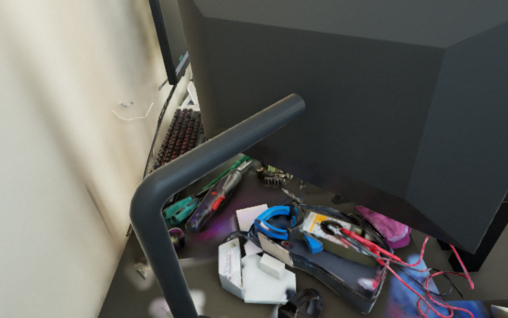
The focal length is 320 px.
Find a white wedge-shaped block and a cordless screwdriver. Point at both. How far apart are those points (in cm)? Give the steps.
White wedge-shaped block: pixel (232, 253), depth ~ 60.6 cm
Cordless screwdriver: pixel (196, 221), depth ~ 68.5 cm
Offset in the image plane ~ 9.4 cm
Depth offset = 68.5 - 60.6 = 7.9 cm
Distance = sqrt(offset in the image plane**2 + depth offset**2) = sqrt(9.4**2 + 7.9**2) = 12.3 cm
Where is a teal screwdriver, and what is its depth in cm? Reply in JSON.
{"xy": [166, 215], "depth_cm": 72.8}
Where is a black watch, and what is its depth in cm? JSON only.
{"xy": [317, 303], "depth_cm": 54.6}
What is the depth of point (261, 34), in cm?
42.1
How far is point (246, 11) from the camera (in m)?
0.425
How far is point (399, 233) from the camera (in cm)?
60.7
